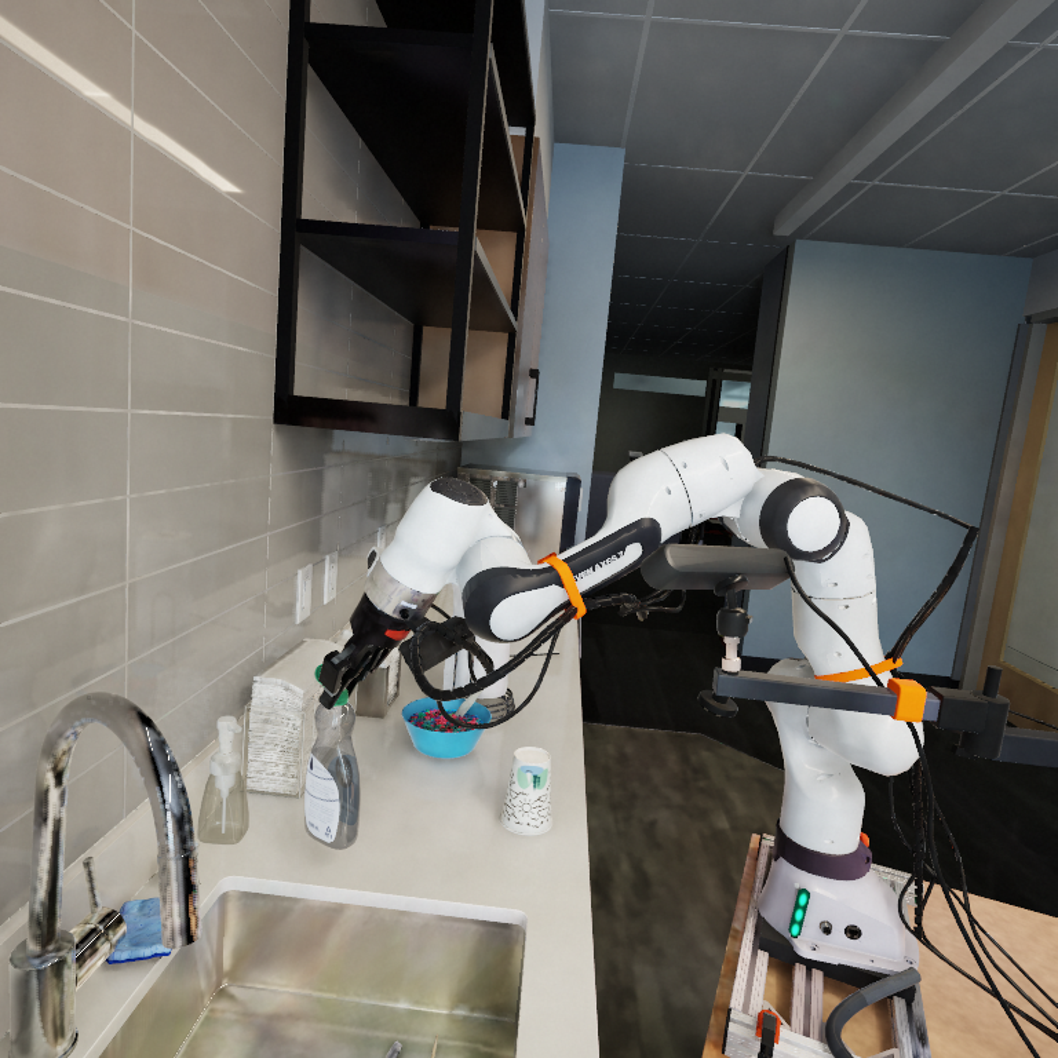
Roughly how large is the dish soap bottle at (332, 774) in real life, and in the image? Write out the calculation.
True size ≈ 19.6 cm
Opposite edges: (332, 708), (332, 848)
Apparent size = 848 - 708 = 140 px
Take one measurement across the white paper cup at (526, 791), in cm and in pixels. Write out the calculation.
True size ≈ 7.0 cm
Opposite edges: (506, 791), (550, 791)
Apparent size = 550 - 506 = 44 px
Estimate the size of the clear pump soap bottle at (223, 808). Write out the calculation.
True size ≈ 10.1 cm
Opposite edges: (223, 775), (223, 844)
Apparent size = 844 - 775 = 69 px
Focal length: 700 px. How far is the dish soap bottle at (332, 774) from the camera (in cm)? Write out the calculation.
Distance from the camera = focal length × true size / apparent size = 700 × 19.6 / 140 = 98.0 cm
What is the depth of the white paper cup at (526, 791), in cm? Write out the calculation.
Distance from the camera = focal length × true size / apparent size = 700 × 7.0 / 44 = 111.4 cm
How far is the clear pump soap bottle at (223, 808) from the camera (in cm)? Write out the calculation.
Distance from the camera = focal length × true size / apparent size = 700 × 10.1 / 69 = 102.5 cm
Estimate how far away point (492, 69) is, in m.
1.177
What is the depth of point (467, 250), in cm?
115.8
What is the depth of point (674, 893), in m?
2.358
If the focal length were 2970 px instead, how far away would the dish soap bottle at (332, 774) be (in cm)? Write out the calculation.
Distance from the camera = focal length × true size / apparent size = 2970 × 19.6 / 140 = 415.8 cm
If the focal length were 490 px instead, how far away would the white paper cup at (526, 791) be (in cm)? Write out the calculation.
Distance from the camera = focal length × true size / apparent size = 490 × 7.0 / 44 = 78.0 cm
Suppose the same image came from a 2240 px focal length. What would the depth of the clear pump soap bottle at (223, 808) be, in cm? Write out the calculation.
Distance from the camera = focal length × true size / apparent size = 2240 × 10.1 / 69 = 327.9 cm
